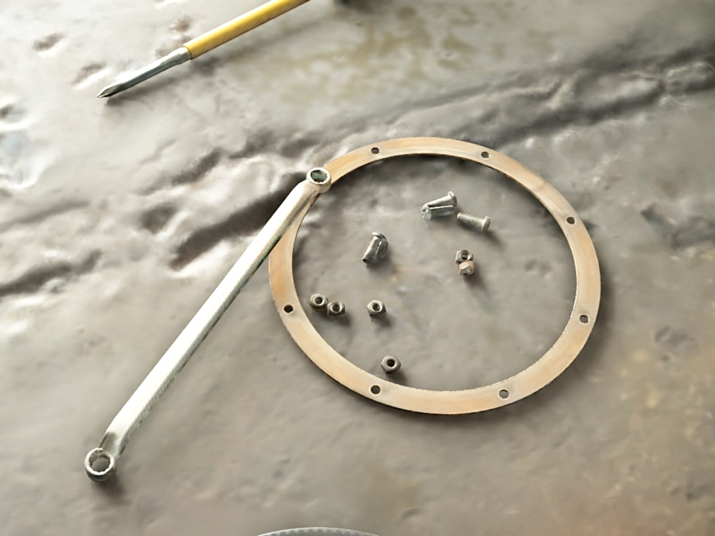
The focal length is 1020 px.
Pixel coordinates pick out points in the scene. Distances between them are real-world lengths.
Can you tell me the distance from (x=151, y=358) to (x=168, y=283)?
3.6 centimetres

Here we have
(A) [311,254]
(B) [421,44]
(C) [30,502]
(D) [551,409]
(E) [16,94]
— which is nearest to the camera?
(C) [30,502]

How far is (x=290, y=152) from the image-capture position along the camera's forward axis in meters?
0.468

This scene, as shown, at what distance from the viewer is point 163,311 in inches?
16.28

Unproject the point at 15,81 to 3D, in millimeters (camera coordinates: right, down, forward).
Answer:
(-162, -88, 479)

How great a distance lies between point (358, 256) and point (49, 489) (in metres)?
0.156

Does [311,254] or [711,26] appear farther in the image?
[711,26]

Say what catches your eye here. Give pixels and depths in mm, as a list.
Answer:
- tan gasket ring (566, 349): 411 mm
- long silver ring spanner (131, 421): 372 mm

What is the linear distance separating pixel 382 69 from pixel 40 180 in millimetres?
170

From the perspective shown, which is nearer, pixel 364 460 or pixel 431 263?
pixel 364 460

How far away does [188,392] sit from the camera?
1.295 ft

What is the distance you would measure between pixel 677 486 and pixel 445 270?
12.6 cm

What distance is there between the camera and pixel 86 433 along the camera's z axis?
0.381m

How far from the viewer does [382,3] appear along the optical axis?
522 mm

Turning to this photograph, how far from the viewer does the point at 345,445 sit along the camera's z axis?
386mm

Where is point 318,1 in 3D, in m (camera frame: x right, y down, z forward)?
(-0.020, -0.136, 0.521)

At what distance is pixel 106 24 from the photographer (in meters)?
0.504

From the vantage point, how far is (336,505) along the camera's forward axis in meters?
0.372
